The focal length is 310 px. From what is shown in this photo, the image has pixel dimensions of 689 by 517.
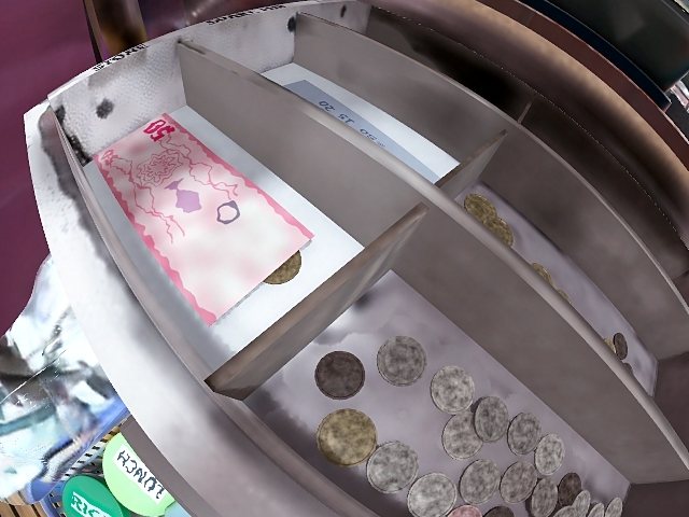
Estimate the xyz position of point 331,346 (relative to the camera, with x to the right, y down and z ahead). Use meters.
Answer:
(-0.006, 0.038, 0.128)

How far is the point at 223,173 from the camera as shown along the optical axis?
6.16 inches

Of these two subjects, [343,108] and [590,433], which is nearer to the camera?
[590,433]

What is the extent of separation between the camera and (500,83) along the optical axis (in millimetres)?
229

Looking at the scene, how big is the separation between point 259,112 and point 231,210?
0.053 metres

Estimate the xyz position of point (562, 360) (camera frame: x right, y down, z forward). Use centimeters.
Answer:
(9.4, 4.4, 10.3)

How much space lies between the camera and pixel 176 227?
0.135m

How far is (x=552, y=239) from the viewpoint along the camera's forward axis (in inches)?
7.40

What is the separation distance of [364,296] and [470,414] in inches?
2.99

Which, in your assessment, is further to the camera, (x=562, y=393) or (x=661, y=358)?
(x=661, y=358)

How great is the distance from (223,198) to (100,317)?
0.097 metres

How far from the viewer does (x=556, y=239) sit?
0.186 m

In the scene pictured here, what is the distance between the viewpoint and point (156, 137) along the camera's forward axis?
0.554ft

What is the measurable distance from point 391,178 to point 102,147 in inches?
7.78

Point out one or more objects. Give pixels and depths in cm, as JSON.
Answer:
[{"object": "pink banknote", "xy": [178, 187], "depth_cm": 15.0}, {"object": "loose coin", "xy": [407, 363], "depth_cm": 12.8}]

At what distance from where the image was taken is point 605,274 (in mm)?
166

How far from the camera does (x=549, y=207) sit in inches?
6.93

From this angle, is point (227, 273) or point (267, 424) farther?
point (227, 273)
